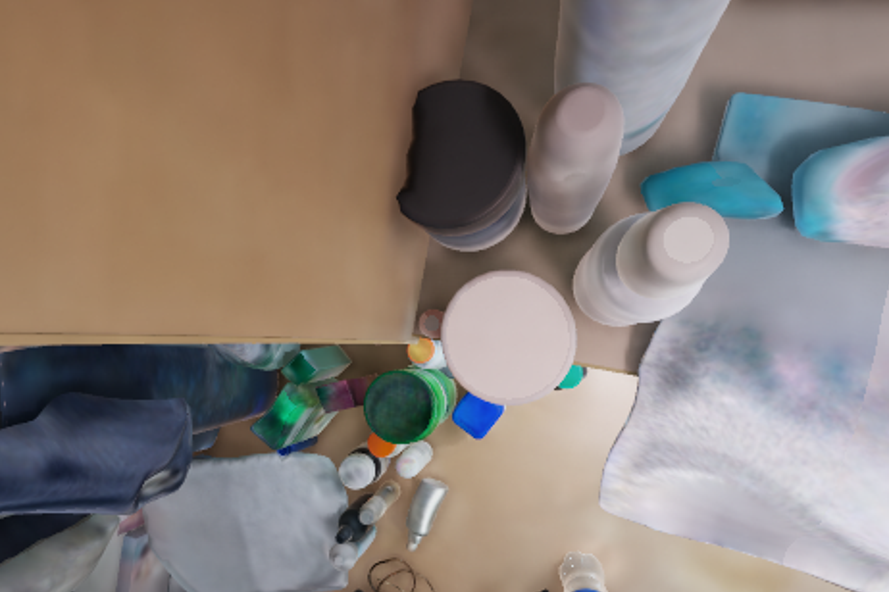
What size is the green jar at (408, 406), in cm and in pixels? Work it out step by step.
Actual span ≈ 10.7 cm
Opposite edges: (364, 406), (445, 406)
Span in pixels = 445 − 364 = 81 px
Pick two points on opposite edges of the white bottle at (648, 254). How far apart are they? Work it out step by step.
Actual span ≈ 4.3 cm
Opposite edges: (637, 213), (666, 317)
Span in pixels = √((666 − 637)² + (317 − 213)²) = 108 px
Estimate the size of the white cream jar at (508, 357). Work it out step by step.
Actual span ≈ 7.0 cm
Opposite edges: (508, 269), (508, 405)
Span in pixels = 405 − 269 = 136 px
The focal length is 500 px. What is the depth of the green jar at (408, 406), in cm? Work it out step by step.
Distance = focal length × actual span ÷ span in pixels = 500 × 10.7 ÷ 81 = 66.0 cm
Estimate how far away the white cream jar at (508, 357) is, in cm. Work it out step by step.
Distance = focal length × actual span ÷ span in pixels = 500 × 7.0 ÷ 136 = 25.7 cm
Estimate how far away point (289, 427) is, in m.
0.72
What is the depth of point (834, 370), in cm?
25.3
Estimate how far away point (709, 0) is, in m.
0.16
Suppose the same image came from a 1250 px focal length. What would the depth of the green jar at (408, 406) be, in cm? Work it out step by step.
Distance = focal length × actual span ÷ span in pixels = 1250 × 10.7 ÷ 81 = 165.1 cm
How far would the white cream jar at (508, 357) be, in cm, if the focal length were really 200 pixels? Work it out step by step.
Distance = focal length × actual span ÷ span in pixels = 200 × 7.0 ÷ 136 = 10.3 cm
